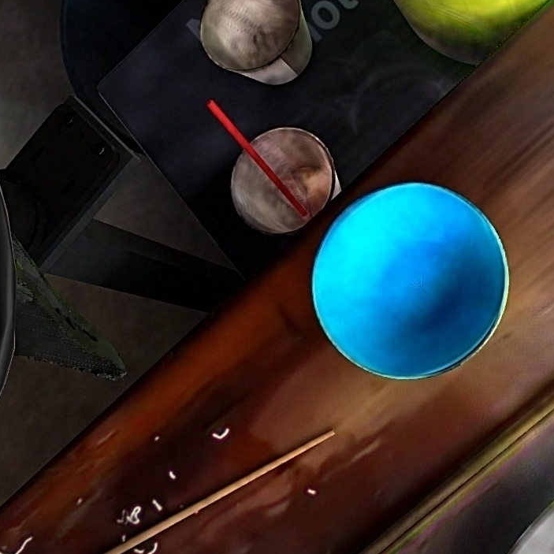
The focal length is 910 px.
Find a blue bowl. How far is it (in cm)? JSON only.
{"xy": [395, 295], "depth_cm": 59.8}
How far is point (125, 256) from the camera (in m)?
0.81
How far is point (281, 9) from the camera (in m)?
0.83
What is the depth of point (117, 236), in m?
0.82
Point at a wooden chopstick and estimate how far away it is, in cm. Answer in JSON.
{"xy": [224, 490], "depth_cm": 62.3}
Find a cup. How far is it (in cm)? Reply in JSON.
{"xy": [271, 177], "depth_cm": 76.8}
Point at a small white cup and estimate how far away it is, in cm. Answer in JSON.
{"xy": [238, 36], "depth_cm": 83.7}
